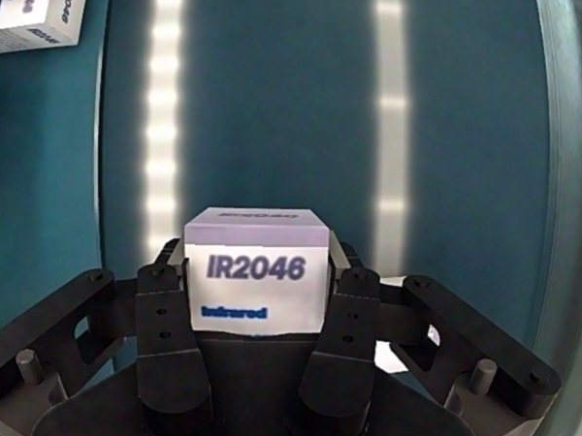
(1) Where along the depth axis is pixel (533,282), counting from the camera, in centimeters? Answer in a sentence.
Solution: Pixel (533,282) sits 26.7 centimetres from the camera.
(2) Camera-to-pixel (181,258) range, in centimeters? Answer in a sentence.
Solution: Seen from the camera, pixel (181,258) lies at a depth of 12.0 centimetres.
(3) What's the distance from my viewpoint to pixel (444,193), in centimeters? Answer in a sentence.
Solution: Pixel (444,193) appears at a camera distance of 25.0 centimetres.
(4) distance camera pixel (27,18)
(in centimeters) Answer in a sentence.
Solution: In camera coordinates, pixel (27,18) has a depth of 15.8 centimetres.
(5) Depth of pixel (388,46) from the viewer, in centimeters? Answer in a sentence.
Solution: Pixel (388,46) sits 23.3 centimetres from the camera.
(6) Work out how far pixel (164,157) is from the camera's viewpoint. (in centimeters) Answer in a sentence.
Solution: The camera sees pixel (164,157) at a depth of 23.2 centimetres.
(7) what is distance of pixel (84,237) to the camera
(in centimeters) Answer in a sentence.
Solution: Pixel (84,237) sits 22.6 centimetres from the camera.
